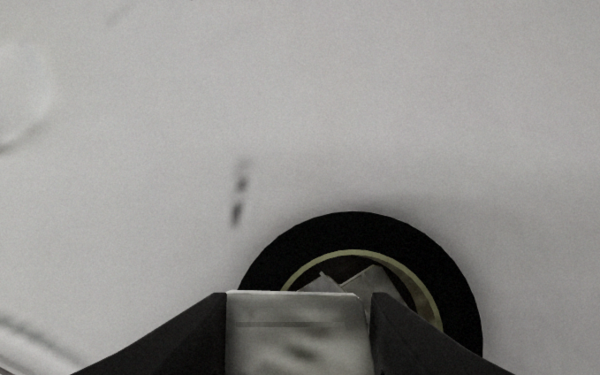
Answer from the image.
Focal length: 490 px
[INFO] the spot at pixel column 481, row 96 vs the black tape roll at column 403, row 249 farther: The spot at pixel column 481, row 96.
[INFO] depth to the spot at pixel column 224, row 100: 0.141 metres.
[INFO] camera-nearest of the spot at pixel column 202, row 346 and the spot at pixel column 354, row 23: The spot at pixel column 202, row 346.
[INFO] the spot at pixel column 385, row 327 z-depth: 0.075 metres.
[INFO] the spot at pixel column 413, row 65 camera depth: 0.141 metres.
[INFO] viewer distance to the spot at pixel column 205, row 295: 0.133 metres.
